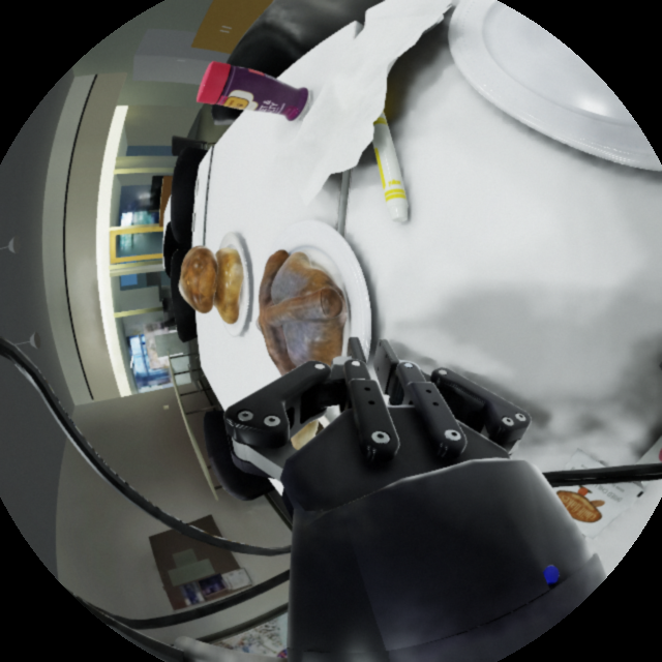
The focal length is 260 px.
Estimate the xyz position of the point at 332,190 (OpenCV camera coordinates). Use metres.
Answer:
(0.001, -0.126, 0.206)

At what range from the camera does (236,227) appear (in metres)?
0.40

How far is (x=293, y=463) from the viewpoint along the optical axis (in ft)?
0.22

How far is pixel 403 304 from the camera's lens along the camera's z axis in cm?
17.0

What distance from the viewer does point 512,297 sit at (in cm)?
11.2

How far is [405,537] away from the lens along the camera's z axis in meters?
0.03

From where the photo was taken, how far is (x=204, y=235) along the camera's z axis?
592 millimetres

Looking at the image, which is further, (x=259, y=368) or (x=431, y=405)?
(x=259, y=368)

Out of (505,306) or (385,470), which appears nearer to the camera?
(385,470)

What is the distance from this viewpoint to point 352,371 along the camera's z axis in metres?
0.12

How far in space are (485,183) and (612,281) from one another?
0.286 ft

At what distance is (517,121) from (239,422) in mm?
200

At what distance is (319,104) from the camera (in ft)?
0.56

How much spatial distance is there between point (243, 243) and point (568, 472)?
450 millimetres

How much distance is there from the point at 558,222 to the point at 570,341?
0.06 metres

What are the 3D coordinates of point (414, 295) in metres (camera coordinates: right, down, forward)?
(0.055, -0.024, 0.162)

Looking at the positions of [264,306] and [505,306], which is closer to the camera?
[505,306]
